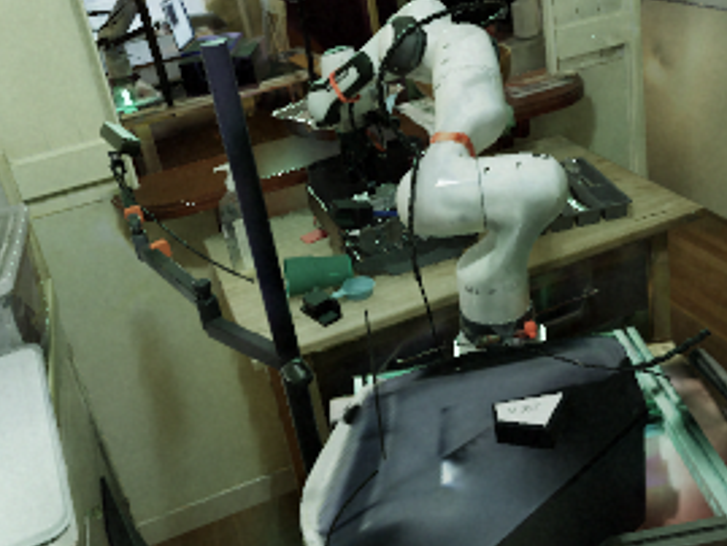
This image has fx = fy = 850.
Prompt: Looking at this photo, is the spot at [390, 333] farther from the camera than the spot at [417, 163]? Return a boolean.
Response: True

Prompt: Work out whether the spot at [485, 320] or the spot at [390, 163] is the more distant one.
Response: spot at [390, 163]

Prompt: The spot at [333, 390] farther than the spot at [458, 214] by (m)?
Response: 0.57

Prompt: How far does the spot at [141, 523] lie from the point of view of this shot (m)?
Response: 2.57

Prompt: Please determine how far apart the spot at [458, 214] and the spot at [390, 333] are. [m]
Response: 0.61

